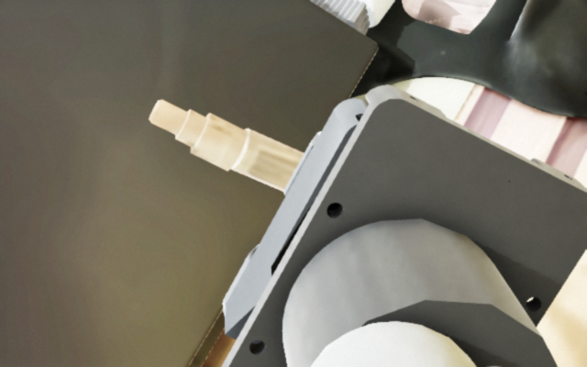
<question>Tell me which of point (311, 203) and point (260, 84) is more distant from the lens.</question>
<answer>point (260, 84)</answer>
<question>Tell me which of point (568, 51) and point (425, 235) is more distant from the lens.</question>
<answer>point (568, 51)</answer>
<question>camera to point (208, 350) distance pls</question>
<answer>0.426 m</answer>
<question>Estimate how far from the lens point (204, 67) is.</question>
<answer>0.464 m</answer>
